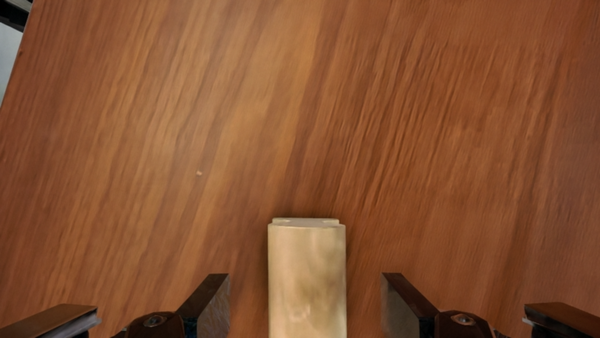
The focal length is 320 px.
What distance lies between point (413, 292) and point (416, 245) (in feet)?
0.20

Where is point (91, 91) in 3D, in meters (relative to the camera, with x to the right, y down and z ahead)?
(-0.102, -0.038, 0.154)

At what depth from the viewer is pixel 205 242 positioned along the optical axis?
153 millimetres

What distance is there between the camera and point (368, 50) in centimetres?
15.3

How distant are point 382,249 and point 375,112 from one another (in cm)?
6.6

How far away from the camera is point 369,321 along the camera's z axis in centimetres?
15.2

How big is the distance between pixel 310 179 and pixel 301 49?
0.06 m

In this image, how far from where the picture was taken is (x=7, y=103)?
154 millimetres

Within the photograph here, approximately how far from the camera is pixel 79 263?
0.15 metres

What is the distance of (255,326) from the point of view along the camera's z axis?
0.499ft

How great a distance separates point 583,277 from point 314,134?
14.6cm

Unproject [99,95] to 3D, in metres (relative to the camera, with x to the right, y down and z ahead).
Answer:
(-0.098, -0.036, 0.154)

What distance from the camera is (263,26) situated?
0.15m

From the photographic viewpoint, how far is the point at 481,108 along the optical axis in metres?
0.15

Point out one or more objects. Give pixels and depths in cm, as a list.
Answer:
- wooden block (319, 251): 12.1 cm
